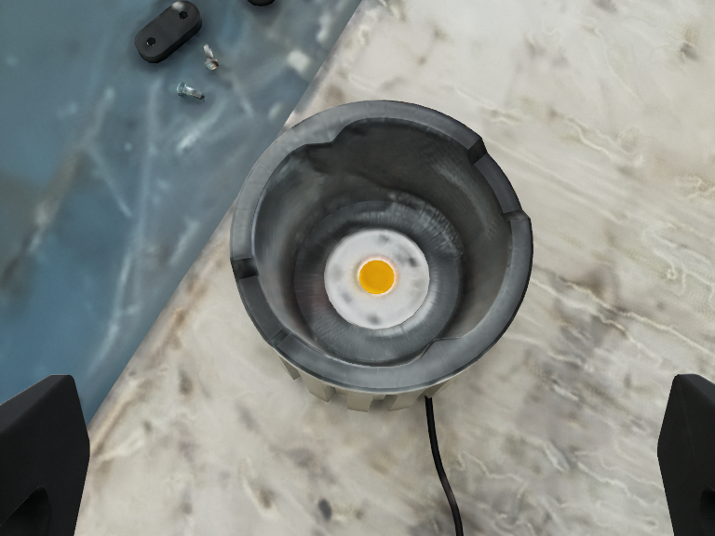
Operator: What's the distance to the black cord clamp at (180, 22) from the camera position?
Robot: That's 24.2 cm.
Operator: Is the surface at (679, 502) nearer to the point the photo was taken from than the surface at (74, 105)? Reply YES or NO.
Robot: YES
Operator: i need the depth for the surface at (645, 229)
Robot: I'd estimate 22.9 cm.
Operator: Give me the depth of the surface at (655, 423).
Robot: It's roughly 21.6 cm from the lens.
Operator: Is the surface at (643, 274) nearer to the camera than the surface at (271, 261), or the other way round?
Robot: The surface at (271, 261) is nearer.
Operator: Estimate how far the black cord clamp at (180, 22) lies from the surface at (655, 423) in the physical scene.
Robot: Close to 16.9 cm.
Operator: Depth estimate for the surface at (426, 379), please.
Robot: About 16.3 cm.
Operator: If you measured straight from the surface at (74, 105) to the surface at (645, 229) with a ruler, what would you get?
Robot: 16.2 cm
